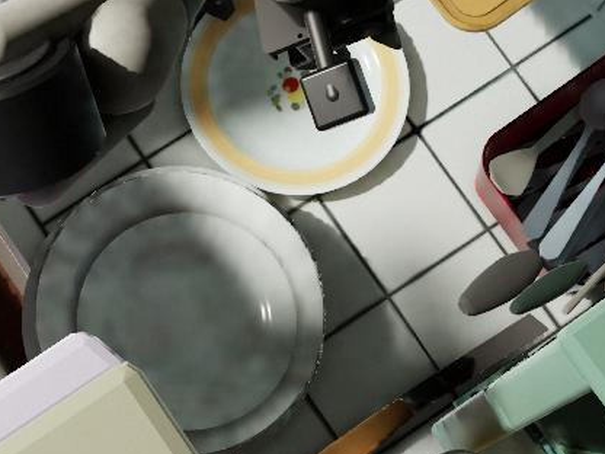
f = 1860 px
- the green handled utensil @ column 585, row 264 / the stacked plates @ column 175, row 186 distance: 0.35 meters
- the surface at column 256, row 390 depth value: 1.52 meters
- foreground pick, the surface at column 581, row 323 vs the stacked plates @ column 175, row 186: The surface at column 581, row 323
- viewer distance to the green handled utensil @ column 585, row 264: 1.56 meters
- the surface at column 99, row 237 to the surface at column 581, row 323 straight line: 0.56 meters
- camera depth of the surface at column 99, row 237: 1.54 meters
